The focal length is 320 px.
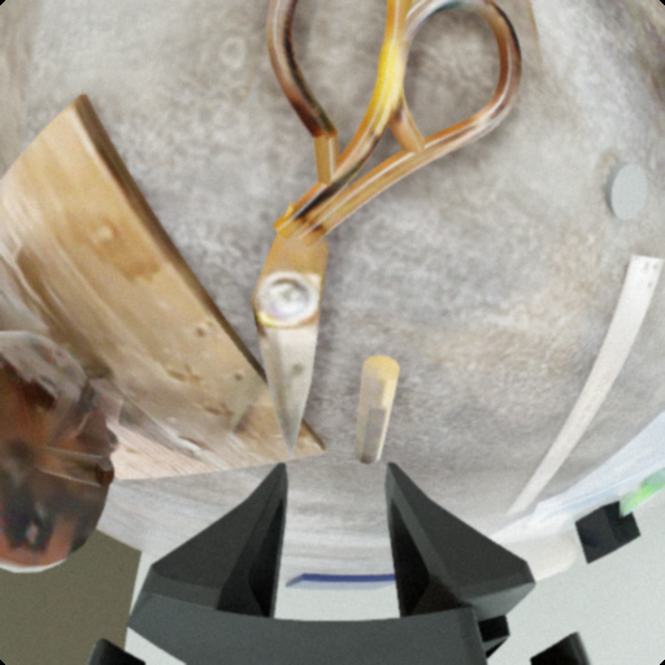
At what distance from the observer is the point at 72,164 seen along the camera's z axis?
66 mm

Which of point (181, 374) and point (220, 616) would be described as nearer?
point (220, 616)

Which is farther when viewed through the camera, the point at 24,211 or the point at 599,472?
the point at 599,472

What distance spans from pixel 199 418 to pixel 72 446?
6.3 centimetres

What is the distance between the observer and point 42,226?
77 millimetres

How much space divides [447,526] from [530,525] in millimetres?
404

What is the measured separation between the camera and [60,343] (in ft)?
0.365

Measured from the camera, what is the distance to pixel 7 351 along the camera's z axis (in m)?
0.071

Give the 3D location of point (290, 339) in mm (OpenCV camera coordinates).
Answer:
(-14, 2, 105)

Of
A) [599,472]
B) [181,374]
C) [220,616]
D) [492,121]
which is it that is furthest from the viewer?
[599,472]

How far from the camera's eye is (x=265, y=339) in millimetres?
105

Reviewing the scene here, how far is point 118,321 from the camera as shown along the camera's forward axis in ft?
0.343

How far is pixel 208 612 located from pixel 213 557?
0.016 metres

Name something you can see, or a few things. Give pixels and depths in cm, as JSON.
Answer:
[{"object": "yellowish short stick", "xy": [368, 448], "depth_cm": 14.1}, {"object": "brown handled scissors", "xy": [295, 294], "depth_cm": 9.5}, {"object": "grey round disc", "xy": [624, 186], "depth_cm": 7.1}, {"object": "black block", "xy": [603, 542], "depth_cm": 32.3}, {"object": "short steel ruler", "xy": [647, 281], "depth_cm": 9.6}, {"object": "long flat strip", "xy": [585, 495], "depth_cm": 26.1}]

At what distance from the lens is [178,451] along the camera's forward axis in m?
0.163

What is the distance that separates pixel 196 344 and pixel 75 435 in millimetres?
72

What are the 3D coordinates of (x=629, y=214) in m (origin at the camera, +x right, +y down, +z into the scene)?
(0.110, -0.043, 0.077)

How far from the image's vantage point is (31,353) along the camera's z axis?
8.4cm
